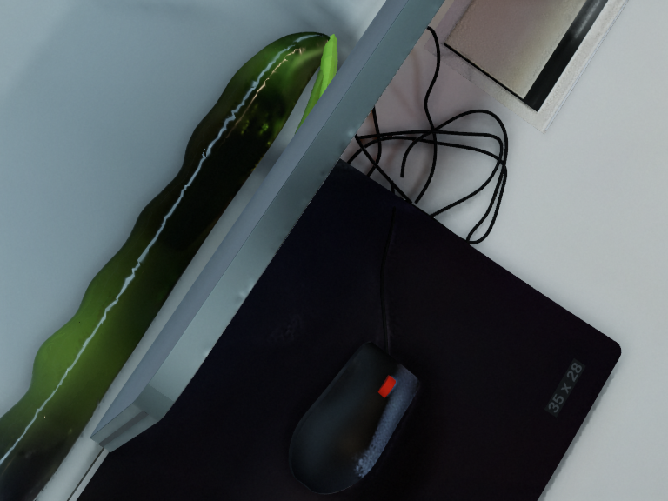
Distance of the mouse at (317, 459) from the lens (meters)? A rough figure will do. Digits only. 1.3
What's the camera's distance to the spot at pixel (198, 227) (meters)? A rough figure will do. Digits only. 1.3
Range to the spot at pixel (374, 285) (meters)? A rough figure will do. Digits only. 1.3
